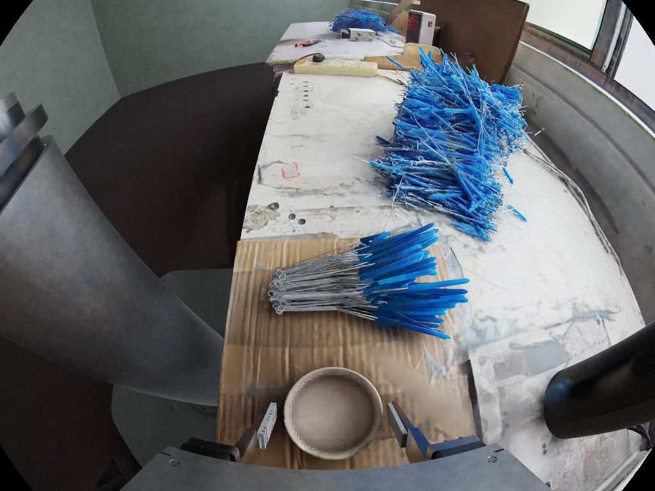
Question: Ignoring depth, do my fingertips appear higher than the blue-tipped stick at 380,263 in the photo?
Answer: no

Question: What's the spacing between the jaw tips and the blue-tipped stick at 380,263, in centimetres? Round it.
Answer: 12

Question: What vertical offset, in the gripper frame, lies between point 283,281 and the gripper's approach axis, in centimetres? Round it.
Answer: up 9

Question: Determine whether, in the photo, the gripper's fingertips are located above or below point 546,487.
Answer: above

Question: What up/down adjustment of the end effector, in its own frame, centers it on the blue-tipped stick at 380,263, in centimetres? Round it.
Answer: up 11

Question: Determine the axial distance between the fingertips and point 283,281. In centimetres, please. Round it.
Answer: 5

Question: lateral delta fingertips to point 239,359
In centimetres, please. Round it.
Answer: left 8

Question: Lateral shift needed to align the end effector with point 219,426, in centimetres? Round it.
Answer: left 9

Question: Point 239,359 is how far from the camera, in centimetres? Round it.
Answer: 20

